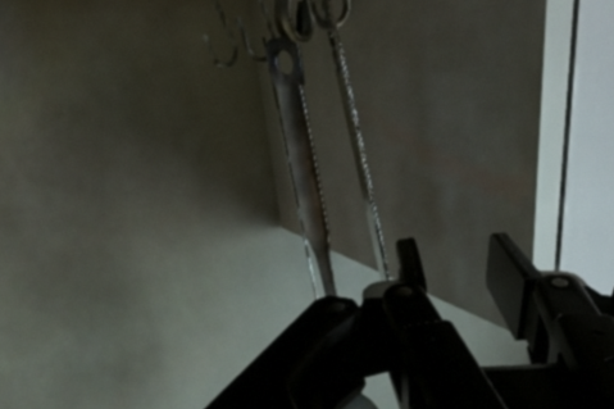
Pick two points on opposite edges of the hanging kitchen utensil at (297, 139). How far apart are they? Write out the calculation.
Physical span ≈ 13.7 cm
Endpoints: (281, 37), (319, 272)
Span in pixels = √((319 − 281)² + (272 − 37)²) = 238 px
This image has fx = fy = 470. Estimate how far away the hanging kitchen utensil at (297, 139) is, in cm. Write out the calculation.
Depth = focal length × physical span ÷ span in pixels = 470 × 13.7 ÷ 238 = 27.1 cm
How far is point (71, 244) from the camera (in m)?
0.42
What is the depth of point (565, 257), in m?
0.25
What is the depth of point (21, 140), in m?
0.38
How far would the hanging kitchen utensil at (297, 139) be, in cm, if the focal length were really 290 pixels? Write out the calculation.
Depth = focal length × physical span ÷ span in pixels = 290 × 13.7 ÷ 238 = 16.7 cm
